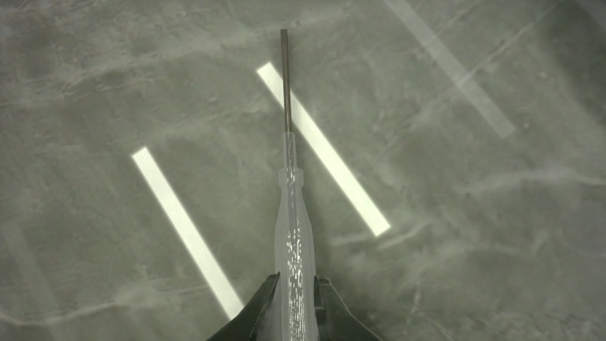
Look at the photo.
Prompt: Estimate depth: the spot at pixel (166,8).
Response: 179 mm.

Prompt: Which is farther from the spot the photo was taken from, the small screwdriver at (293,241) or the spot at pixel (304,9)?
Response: The spot at pixel (304,9).

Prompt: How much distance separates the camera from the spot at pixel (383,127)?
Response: 161 mm.

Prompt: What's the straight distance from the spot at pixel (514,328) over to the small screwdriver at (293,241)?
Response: 90 mm.

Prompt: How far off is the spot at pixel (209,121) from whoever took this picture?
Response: 167 mm.

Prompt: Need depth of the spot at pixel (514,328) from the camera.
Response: 142 mm.

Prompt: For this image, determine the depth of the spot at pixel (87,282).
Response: 158 mm.

